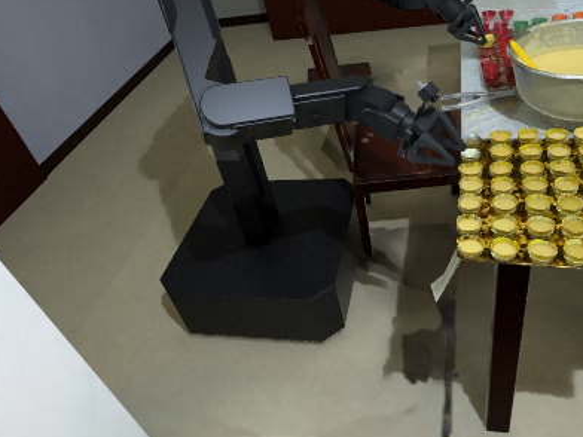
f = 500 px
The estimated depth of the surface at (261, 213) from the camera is 1.6 m.
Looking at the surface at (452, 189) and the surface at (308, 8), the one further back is the surface at (452, 189).
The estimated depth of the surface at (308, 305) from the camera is 1.5 m.
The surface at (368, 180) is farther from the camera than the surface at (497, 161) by 0.7 m.
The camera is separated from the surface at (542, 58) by 1.0 m.
